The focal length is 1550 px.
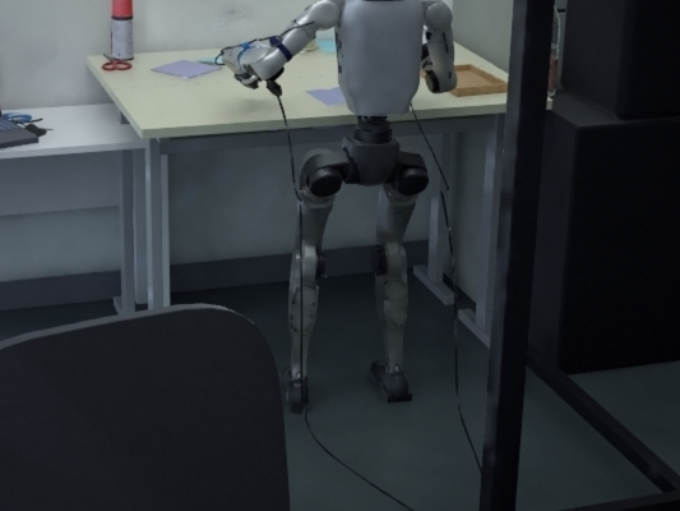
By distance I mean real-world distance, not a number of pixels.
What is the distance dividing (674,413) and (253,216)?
147.2 cm

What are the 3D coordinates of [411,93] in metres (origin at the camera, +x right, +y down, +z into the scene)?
(0.177, -0.399, 3.838)

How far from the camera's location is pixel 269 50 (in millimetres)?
3755

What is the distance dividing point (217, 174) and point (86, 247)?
46.2 cm

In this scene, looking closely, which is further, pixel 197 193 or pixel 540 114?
pixel 197 193

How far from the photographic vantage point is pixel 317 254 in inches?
161.40

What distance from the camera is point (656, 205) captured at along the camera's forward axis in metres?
4.280

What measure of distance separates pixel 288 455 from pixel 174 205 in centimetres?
116.4

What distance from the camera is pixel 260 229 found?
4.915 m

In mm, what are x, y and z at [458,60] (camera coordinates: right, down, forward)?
(350, -574, 4582)

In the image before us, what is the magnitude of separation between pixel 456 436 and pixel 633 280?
725 millimetres

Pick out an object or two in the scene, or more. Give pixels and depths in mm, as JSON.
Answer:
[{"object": "flat purple paper", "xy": [190, 68], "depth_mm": 4400}, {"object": "spray can", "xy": [124, 36], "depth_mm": 4449}, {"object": "wooden tray", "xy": [463, 92], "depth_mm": 4205}]

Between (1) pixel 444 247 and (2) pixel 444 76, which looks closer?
(2) pixel 444 76

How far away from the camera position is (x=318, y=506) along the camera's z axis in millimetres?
3680

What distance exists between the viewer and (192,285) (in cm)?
489.2

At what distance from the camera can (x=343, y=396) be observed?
13.873 ft

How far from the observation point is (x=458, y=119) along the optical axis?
433.2cm

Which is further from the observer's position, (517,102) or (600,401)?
(600,401)
